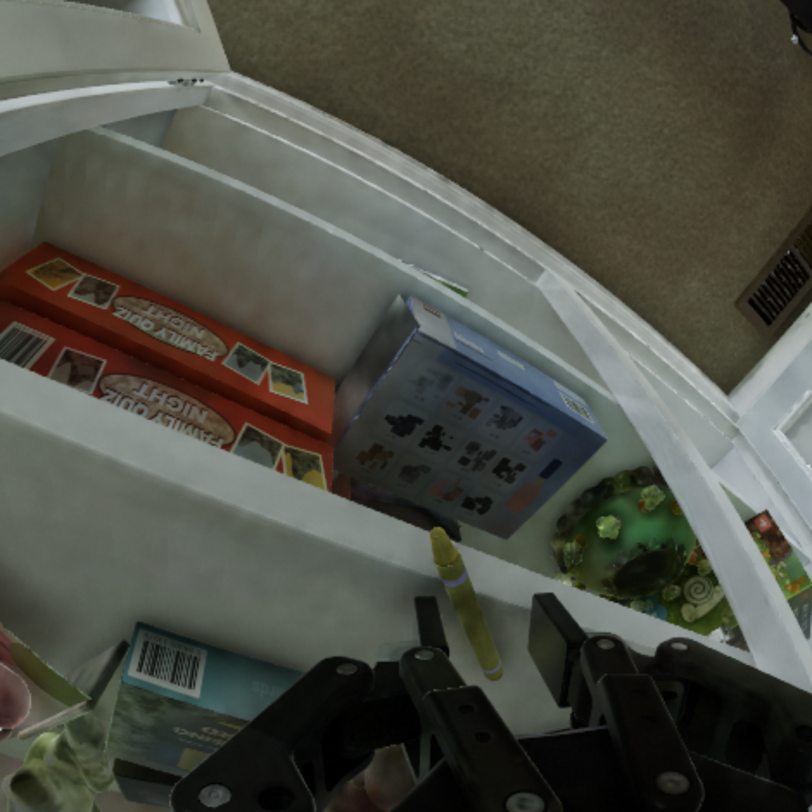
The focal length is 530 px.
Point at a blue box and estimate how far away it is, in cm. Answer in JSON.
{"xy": [444, 441], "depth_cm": 41.0}
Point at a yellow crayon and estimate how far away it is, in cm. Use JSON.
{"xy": [458, 581], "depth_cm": 15.3}
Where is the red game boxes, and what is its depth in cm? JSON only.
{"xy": [197, 353], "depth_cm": 35.6}
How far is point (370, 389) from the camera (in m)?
0.385
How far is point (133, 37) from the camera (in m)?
0.254
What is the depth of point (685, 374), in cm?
80.8
